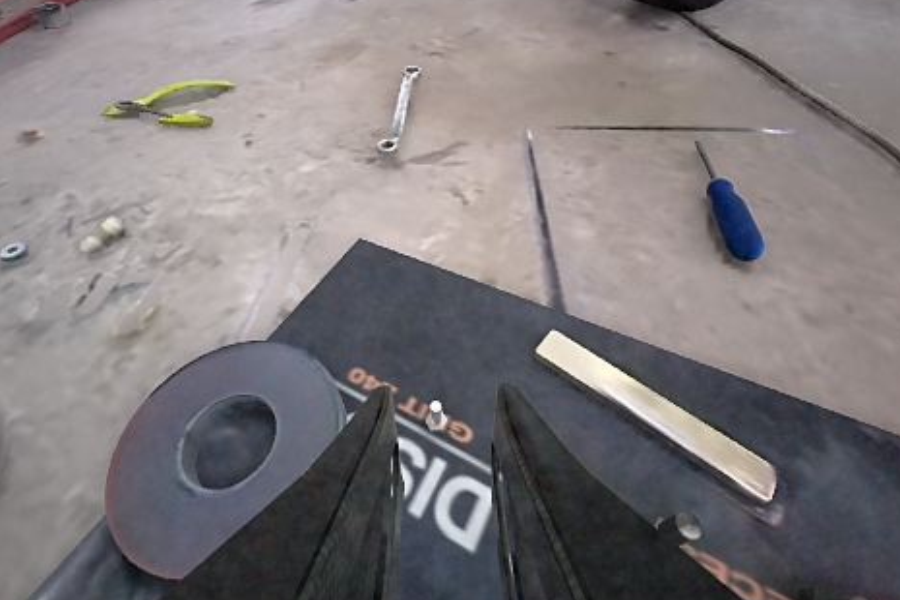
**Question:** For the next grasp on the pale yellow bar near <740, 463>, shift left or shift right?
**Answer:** right

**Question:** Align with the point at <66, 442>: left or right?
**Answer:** left

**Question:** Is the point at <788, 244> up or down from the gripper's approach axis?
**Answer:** down

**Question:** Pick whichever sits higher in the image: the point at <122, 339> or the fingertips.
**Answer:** the point at <122, 339>

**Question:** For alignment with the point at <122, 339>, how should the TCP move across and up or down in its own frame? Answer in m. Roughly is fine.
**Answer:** 0.18 m to the left; 0.07 m down

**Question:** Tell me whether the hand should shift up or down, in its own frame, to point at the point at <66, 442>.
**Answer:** down

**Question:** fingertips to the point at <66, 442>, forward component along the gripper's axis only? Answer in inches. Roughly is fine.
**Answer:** roughly 3 in

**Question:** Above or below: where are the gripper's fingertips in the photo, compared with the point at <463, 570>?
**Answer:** above

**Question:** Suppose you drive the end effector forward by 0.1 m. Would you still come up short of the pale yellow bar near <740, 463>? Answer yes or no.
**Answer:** no

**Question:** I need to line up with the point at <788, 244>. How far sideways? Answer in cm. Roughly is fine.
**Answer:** 23 cm to the right

